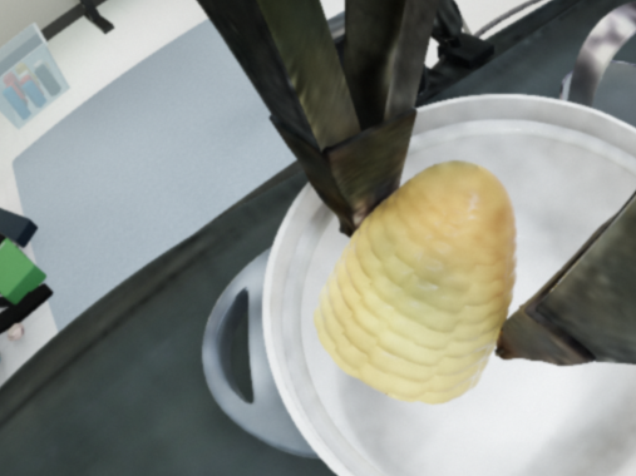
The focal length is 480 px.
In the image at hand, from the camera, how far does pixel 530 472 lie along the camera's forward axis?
114 millimetres

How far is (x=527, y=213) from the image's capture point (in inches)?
6.04

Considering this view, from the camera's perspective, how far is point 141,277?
0.198 metres

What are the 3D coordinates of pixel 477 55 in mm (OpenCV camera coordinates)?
(81, -95, 224)

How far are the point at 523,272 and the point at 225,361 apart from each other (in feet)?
0.336

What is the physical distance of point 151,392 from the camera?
6.46 inches

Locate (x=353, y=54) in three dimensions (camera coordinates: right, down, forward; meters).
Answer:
(0.006, -0.034, 0.084)

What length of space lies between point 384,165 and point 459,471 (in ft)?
0.293

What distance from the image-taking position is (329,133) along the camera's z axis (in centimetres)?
7.6

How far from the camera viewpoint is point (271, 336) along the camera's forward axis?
0.323 ft

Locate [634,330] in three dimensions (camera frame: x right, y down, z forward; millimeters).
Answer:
(33, 9, 41)

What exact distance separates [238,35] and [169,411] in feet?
0.448

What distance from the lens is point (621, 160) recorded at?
11.2cm

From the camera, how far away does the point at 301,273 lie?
11.8cm

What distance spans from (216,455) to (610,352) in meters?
0.131

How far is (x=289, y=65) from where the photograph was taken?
6.3cm

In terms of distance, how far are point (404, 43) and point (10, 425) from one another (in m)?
0.213

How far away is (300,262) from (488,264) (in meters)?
0.055
